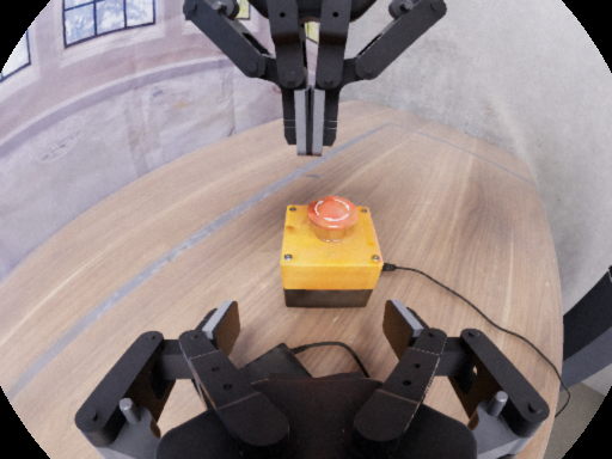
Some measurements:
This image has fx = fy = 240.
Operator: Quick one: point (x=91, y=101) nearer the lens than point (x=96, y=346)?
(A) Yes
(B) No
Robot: B
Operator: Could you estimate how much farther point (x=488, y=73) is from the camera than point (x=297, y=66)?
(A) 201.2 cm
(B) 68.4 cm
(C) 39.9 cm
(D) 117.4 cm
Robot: C
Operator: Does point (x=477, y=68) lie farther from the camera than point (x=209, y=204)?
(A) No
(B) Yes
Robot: B
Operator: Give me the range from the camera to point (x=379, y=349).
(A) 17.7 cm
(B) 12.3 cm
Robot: A
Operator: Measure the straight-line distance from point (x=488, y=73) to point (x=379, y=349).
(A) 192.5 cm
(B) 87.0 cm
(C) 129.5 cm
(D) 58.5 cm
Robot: B
